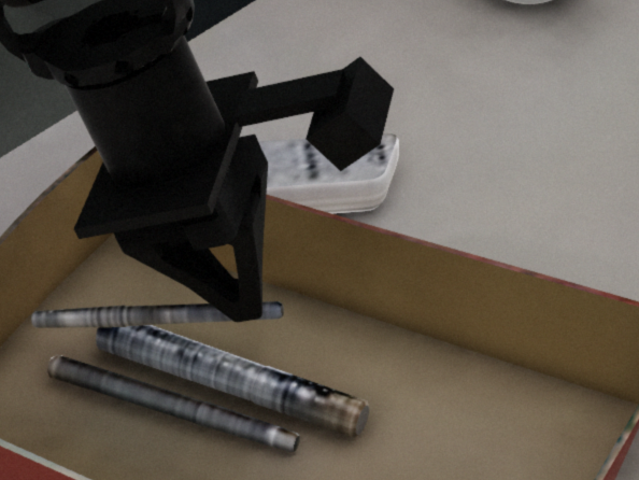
3D dist the thin grey rod at x=58, y=321 to the dark slim rod at x=85, y=379: 5.7 cm
3D dist the point at x=79, y=400 to the point at x=73, y=446: 3.2 cm
3D dist the point at x=143, y=356 to the point at x=170, y=72: 22.1 cm
3D dist the point at x=140, y=422 to the point at x=110, y=221: 17.6 cm
the thin grey rod at x=58, y=321 z distance from camera: 94.3 cm
measured depth of the dark slim rod at x=85, y=379: 99.0 cm
farther from viewpoint the point at x=143, y=356 vs the point at x=110, y=221: the point at x=143, y=356
viewer distance to the point at x=146, y=426: 97.7 cm
